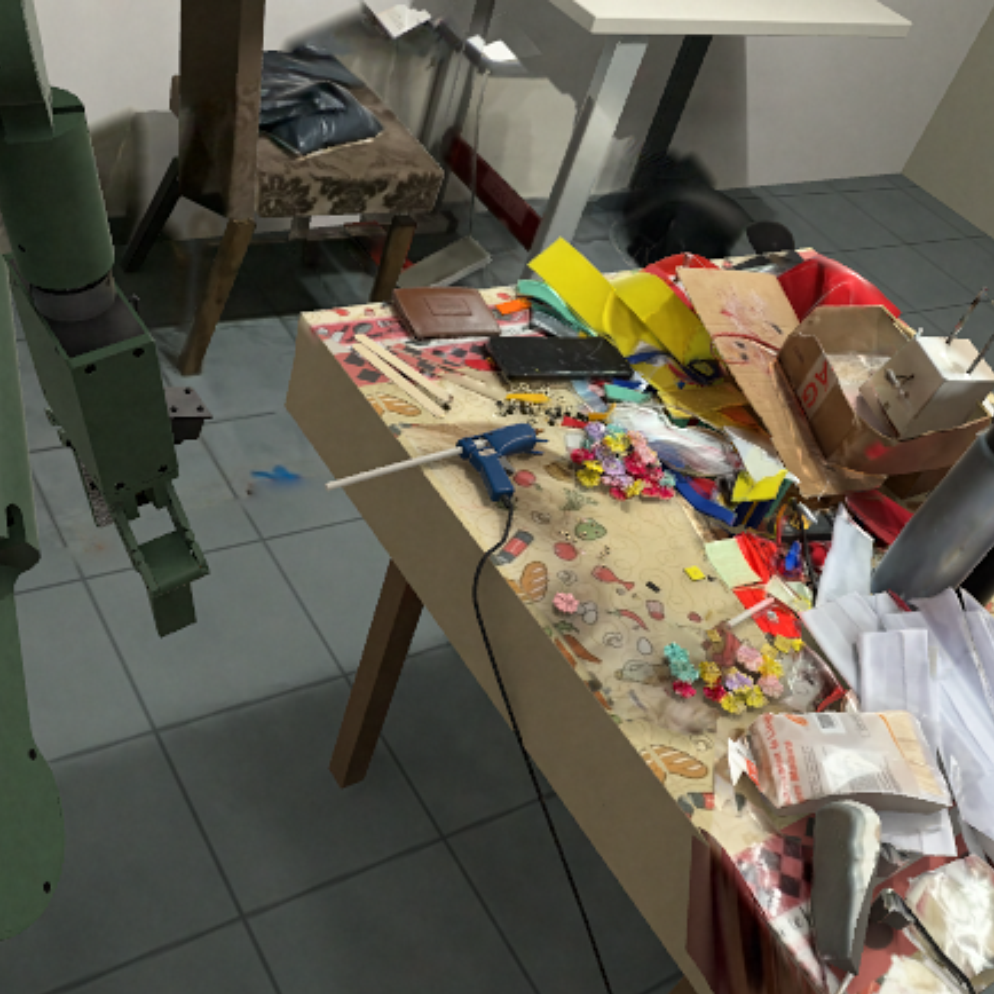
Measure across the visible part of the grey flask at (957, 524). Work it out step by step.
Actual span ≈ 7.3 cm
Opposite edges: (925, 496), (987, 551)
Apparent span = √((987 − 925)² + (551 − 496)²) = 83 px
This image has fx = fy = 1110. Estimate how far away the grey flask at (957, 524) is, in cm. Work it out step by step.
Depth = focal length × actual span ÷ apparent span = 1110 × 7.3 ÷ 83 = 97.6 cm
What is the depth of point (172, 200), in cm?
230.5
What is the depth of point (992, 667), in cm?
96.7
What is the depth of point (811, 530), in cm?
111.5
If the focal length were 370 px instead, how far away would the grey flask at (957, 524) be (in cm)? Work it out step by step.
Depth = focal length × actual span ÷ apparent span = 370 × 7.3 ÷ 83 = 32.5 cm
